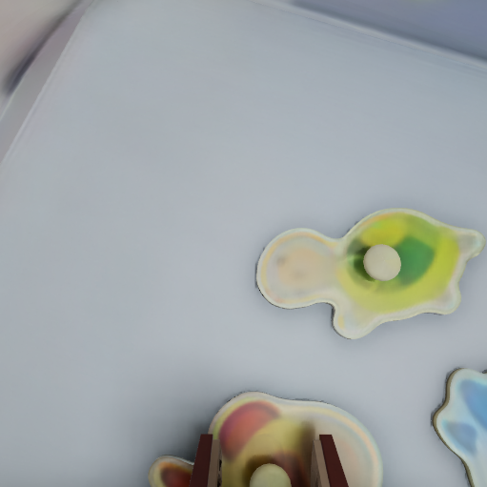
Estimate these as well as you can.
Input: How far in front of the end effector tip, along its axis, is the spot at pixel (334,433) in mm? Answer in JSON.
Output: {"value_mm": 13}
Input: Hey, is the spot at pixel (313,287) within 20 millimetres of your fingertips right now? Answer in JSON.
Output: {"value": false}
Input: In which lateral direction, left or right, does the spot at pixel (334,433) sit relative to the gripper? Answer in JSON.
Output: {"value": "right"}
